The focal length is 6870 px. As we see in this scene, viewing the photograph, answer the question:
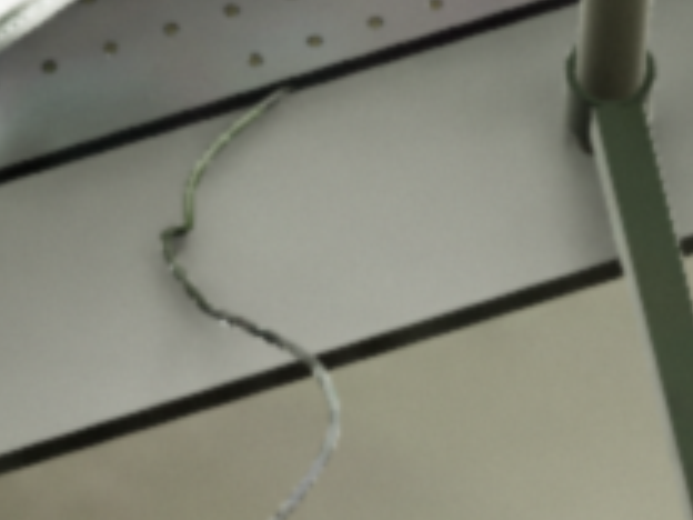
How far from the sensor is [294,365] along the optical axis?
2.66m

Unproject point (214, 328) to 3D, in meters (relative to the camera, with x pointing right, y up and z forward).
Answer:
(-0.051, -0.026, 2.668)

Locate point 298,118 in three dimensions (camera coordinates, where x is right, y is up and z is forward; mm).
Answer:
(-19, 56, 2722)

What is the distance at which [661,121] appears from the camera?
272.4 centimetres

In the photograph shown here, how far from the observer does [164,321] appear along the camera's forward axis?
266.9cm

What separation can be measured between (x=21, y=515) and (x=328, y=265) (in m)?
0.95

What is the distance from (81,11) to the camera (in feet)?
8.97

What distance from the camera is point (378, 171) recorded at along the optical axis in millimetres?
2709

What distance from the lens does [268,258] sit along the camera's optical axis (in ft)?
8.81

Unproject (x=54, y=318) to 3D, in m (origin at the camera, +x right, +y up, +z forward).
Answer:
(-0.113, -0.023, 2.669)

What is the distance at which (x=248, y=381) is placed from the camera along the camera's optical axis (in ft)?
8.72

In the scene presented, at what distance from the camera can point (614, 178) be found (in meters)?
2.66

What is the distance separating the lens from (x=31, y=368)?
2657 mm
